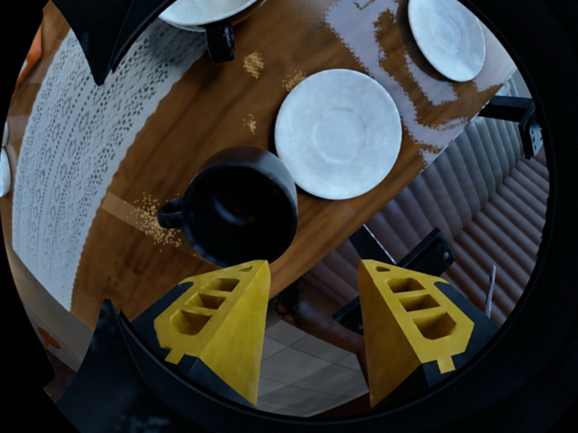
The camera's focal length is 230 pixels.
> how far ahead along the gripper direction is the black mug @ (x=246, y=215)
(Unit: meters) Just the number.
0.119
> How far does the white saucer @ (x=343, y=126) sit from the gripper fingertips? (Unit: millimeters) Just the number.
159
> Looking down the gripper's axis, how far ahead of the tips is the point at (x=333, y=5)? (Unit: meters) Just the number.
0.172
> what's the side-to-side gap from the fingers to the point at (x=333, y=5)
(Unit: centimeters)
right: 1.9
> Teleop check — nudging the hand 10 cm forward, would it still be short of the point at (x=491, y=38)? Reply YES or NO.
YES.
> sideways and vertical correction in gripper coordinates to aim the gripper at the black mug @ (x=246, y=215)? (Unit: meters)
left: 0.069 / down: 0.049
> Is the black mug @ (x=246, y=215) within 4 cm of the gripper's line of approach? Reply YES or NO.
NO.
